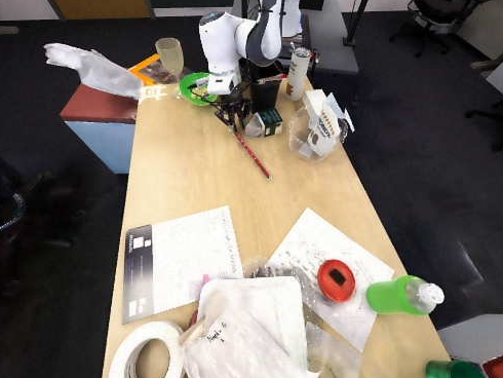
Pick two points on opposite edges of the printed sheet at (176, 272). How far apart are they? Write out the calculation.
True size ≈ 21.2 cm
Opposite edges: (165, 221), (184, 304)
Apparent size = √((184 - 165)² + (304 - 221)²) = 85 px
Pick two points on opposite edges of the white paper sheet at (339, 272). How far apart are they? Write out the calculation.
True size ≈ 19.3 cm
Opposite edges: (317, 303), (359, 245)
Apparent size = √((359 - 317)² + (303 - 245)²) = 72 px
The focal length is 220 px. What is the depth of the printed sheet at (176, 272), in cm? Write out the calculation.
Depth = focal length × true size / apparent size = 220 × 21.2 / 85 = 54.9 cm
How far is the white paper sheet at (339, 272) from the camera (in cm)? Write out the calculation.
Depth = focal length × true size / apparent size = 220 × 19.3 / 72 = 59.0 cm
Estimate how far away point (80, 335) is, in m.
1.04
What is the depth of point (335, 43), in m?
1.18
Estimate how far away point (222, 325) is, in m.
0.44
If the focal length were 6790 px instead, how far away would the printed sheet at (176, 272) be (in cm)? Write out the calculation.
Depth = focal length × true size / apparent size = 6790 × 21.2 / 85 = 1693.5 cm
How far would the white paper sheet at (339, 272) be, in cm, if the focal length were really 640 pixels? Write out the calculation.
Depth = focal length × true size / apparent size = 640 × 19.3 / 72 = 171.6 cm
